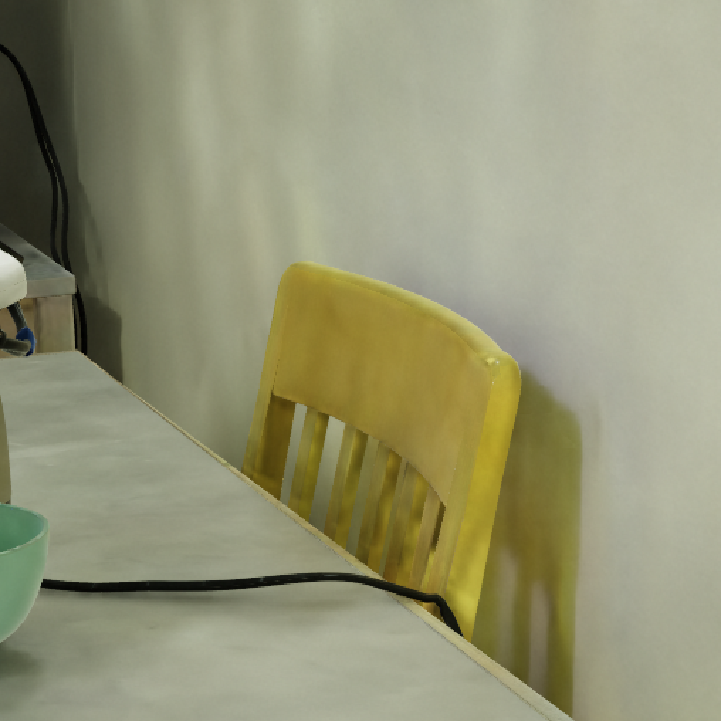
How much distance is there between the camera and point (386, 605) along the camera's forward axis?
154.1 centimetres

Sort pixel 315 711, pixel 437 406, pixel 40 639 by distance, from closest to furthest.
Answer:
1. pixel 315 711
2. pixel 40 639
3. pixel 437 406

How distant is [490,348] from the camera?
1586 millimetres

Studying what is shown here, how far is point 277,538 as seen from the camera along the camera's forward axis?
66.61 inches

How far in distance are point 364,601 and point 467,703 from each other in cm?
19.6

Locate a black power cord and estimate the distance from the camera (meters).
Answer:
[186, 585], 1.567 meters

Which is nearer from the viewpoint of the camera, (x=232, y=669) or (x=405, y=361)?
(x=232, y=669)

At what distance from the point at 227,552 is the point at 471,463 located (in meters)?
0.20

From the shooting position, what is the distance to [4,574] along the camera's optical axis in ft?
4.60

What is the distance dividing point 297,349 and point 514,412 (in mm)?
365

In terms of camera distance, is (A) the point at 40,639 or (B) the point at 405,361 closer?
(A) the point at 40,639

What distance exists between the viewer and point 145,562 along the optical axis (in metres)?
1.65

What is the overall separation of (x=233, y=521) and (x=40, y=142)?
1.30 meters

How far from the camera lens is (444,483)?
5.259 feet

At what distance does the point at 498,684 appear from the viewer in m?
1.39

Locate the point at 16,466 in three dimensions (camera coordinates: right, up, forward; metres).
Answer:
(-0.258, -0.079, 1.909)

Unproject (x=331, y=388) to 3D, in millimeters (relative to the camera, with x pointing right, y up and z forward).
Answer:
(-21, -20, 1843)

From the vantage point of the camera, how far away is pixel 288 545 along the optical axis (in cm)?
167.4

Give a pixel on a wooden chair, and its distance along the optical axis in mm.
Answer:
(406, 351), 1737 mm
